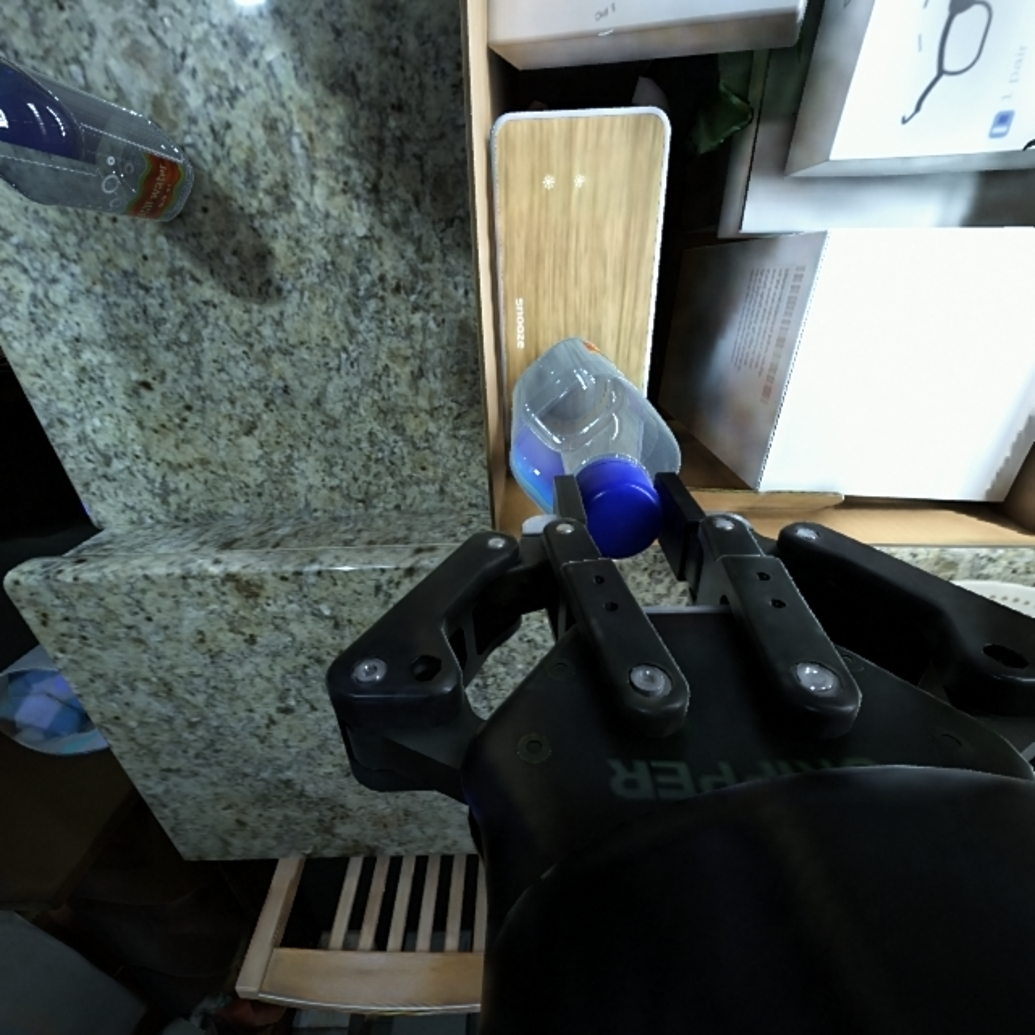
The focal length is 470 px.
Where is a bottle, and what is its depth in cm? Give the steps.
Pixel: (565, 413)
Edges: (517, 482), (638, 391)
Span in the image = √((638 − 517)² + (482 − 391)²) = 151 px
Physical span ≈ 6.1 cm
Depth = focal length × physical span ÷ span in the image = 470 × 6.1 ÷ 151 = 19.0 cm
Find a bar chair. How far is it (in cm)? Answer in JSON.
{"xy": [350, 992], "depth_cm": 68.9}
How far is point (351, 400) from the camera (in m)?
0.486
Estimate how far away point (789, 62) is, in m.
0.238
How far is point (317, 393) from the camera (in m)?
0.483
